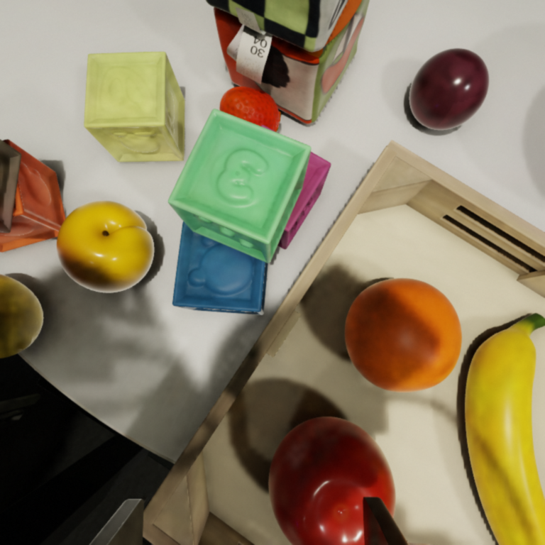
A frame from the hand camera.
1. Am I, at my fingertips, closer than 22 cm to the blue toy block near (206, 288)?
Yes.
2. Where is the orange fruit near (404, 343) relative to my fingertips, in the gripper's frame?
Right: 8.0 cm, then up: 6.6 cm, then forward: 3.9 cm.
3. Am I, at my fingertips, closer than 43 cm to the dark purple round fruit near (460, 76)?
Yes.
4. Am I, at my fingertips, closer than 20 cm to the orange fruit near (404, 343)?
Yes.
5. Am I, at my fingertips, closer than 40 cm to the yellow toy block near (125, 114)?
Yes.
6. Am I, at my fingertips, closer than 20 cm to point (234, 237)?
Yes.
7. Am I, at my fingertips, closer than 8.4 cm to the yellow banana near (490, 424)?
No.
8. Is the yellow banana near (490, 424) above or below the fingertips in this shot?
Above.
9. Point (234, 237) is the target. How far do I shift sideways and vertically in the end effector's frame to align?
Left: 1.5 cm, then up: 12.7 cm.
